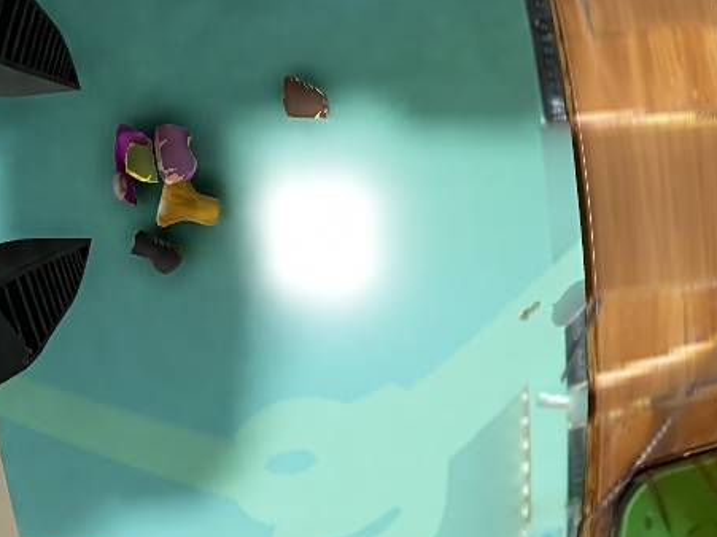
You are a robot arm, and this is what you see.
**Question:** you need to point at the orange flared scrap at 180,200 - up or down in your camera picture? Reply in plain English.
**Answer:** The answer is down.

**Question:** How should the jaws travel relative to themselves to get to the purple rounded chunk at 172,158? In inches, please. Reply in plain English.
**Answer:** 1.3 inches to the right, 0.1 inches up and 0.9 inches forward, relative to the hand.

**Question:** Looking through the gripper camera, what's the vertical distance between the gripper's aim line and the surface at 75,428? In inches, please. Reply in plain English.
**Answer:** You need 3.8 inches down.

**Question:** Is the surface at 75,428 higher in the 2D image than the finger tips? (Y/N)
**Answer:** N.

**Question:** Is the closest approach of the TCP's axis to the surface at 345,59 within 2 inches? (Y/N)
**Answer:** N

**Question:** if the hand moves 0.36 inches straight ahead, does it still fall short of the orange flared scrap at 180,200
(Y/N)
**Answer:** Y

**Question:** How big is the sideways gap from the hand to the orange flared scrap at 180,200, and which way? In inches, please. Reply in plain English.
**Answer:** I'd say 1.4 inches to the right.

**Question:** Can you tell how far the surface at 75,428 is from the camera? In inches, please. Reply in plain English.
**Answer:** I'd say 8.9 inches.

